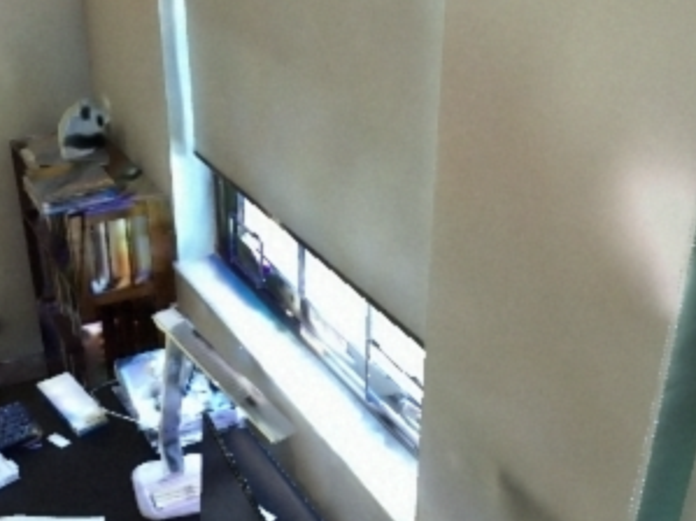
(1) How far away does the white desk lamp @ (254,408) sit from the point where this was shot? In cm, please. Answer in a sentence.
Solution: The camera depth at the white desk lamp @ (254,408) is 164 centimeters.
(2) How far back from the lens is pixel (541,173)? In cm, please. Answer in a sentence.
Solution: The camera is separated from pixel (541,173) by 129 centimeters.
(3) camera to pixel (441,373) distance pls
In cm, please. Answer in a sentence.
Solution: By my estimate, pixel (441,373) is 161 centimeters from the camera.
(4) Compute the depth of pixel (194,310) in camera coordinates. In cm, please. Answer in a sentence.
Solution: From the viewpoint of this photo, pixel (194,310) is 278 centimeters away.
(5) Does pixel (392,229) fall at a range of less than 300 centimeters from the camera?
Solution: yes
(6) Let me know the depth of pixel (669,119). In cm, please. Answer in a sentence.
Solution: From the lens, pixel (669,119) is about 109 centimeters away.
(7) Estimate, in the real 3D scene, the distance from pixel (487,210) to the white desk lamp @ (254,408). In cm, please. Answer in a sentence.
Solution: Taking depth into account, pixel (487,210) and the white desk lamp @ (254,408) are 53 centimeters apart.
